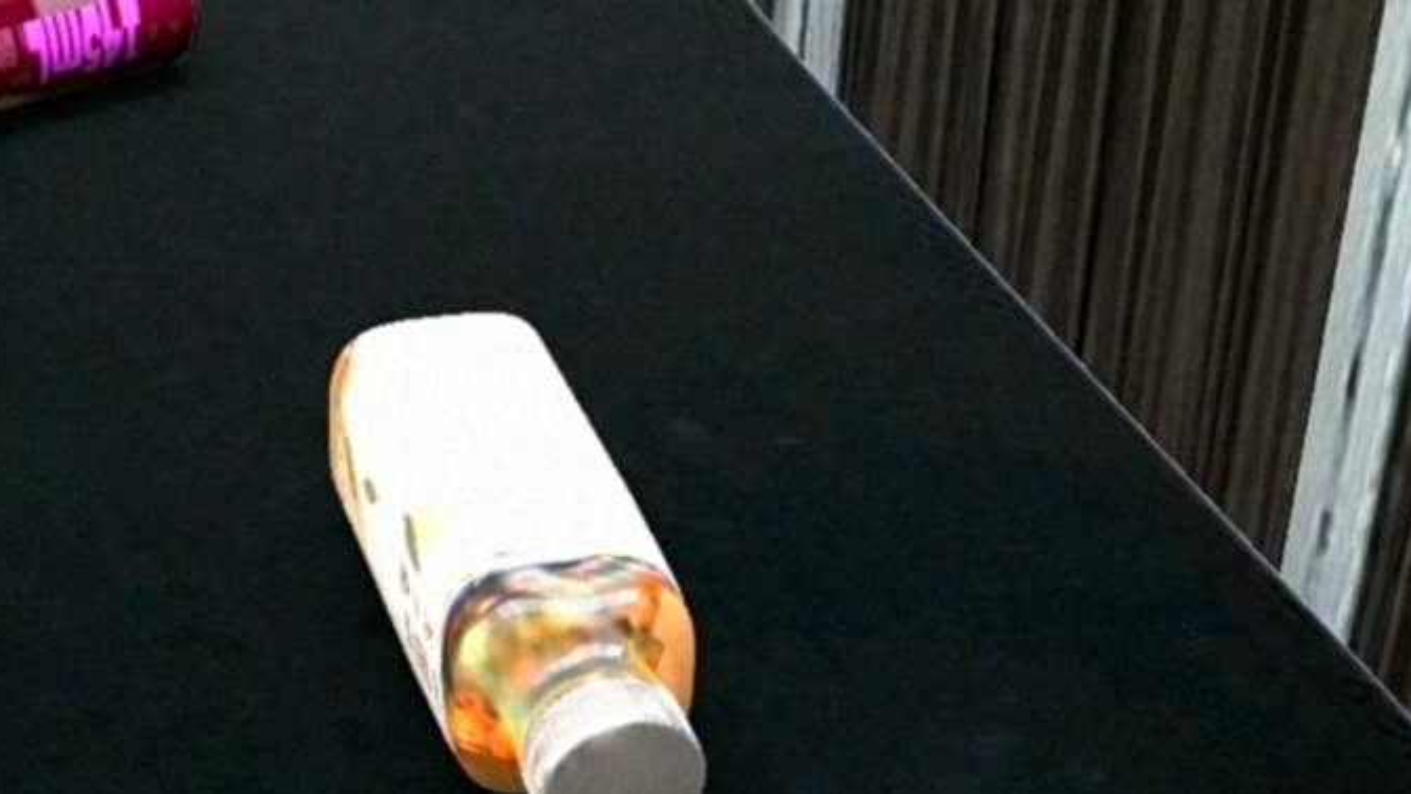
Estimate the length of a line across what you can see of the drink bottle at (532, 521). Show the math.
Actual span: about 7.0 cm
Edges: (381, 594), (621, 479)
Span in the image = sqrt((621 - 381)^2 + (594 - 479)^2) = 266 px
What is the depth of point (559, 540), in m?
0.842
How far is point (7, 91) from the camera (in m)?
1.122
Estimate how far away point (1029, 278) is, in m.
2.033
